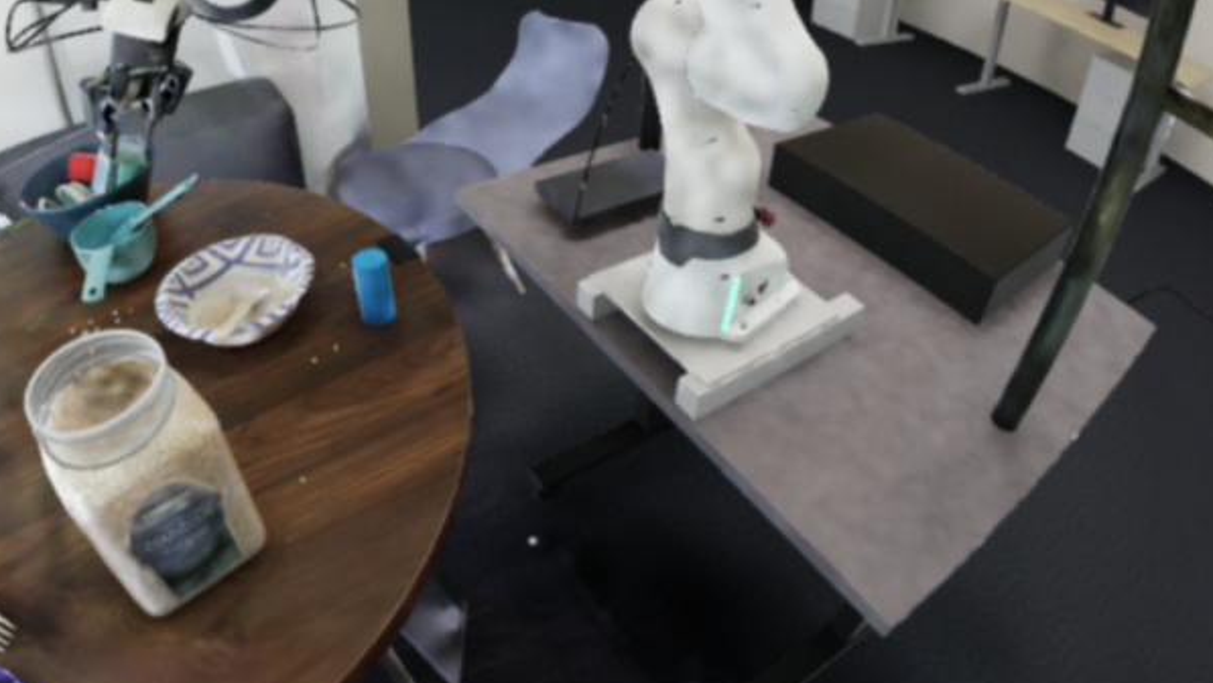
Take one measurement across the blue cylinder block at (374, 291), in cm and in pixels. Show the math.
Real size ≈ 6.5 cm
Endpoints: (367, 250), (380, 325)
Size in the image = √((380 - 367)² + (325 - 250)²) = 76 px
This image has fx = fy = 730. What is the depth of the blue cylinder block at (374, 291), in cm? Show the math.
Depth = focal length × real size / size in the image = 730 × 6.5 / 76 = 62.4 cm
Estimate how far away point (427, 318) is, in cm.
62.6
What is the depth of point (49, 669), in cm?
35.6
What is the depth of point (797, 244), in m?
1.14
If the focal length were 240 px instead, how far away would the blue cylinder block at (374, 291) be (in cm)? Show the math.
Depth = focal length × real size / size in the image = 240 × 6.5 / 76 = 20.5 cm
